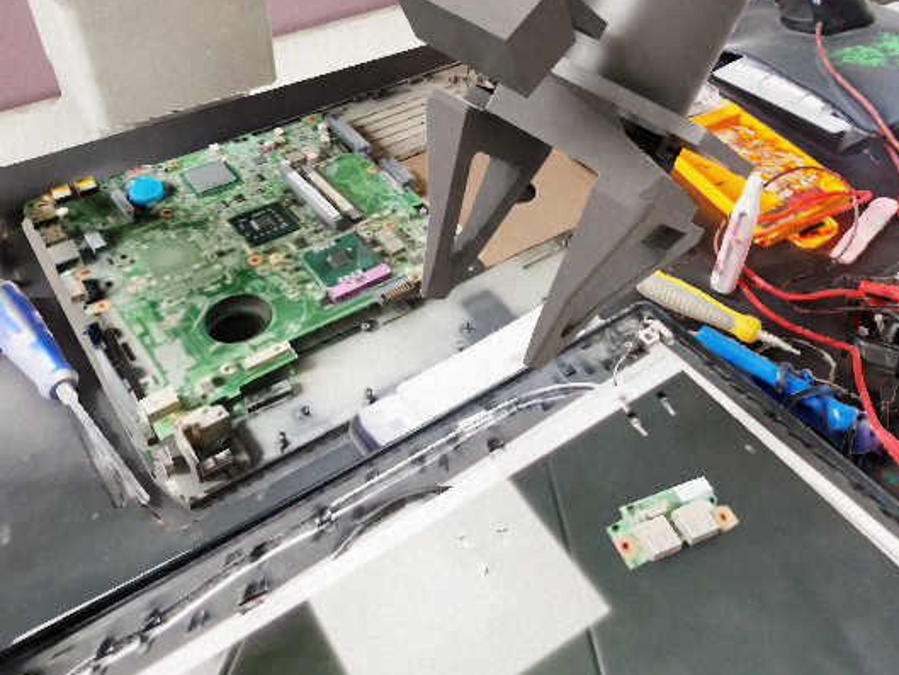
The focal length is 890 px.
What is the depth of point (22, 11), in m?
1.749
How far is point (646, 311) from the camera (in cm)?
47.0
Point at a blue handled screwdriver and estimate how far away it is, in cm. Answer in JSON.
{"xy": [26, 346], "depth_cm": 44.8}
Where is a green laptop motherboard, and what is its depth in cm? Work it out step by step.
Position in the image: (356, 232)
Endpoints: (103, 316), (370, 159)
Apparent size = √((370 − 103)² + (316 − 159)²) = 310 px
Actual size ≈ 19.5 cm
Depth = focal length × actual size / apparent size = 890 × 19.5 / 310 = 56.0 cm
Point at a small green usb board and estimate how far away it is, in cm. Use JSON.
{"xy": [639, 534], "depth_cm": 35.5}
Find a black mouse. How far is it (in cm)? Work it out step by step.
Position in the image: (797, 5)
Endpoints: (774, 5), (871, 5)
Apparent size = 871 − 774 = 97 px
Actual size ≈ 8.2 cm
Depth = focal length × actual size / apparent size = 890 × 8.2 / 97 = 75.2 cm
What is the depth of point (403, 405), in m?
0.445
